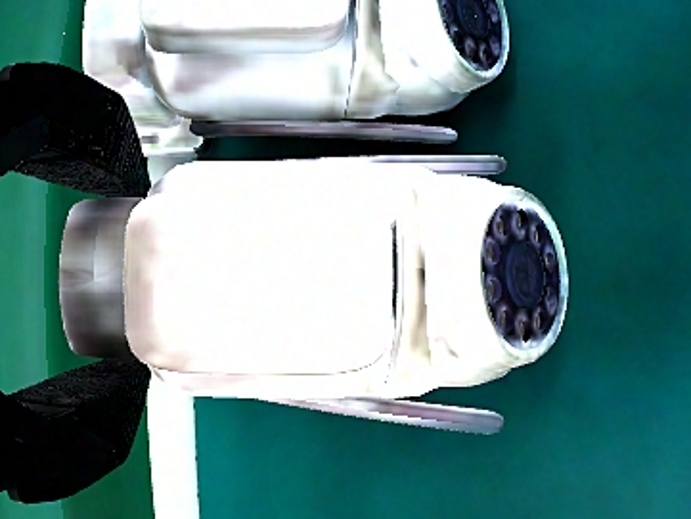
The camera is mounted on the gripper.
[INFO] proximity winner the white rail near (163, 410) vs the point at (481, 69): point at (481, 69)
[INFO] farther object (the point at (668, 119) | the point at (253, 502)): point at (253, 502)
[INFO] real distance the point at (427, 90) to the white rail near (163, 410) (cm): 24
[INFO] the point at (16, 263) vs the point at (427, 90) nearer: point at (427, 90)
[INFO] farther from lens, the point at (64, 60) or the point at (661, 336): point at (64, 60)
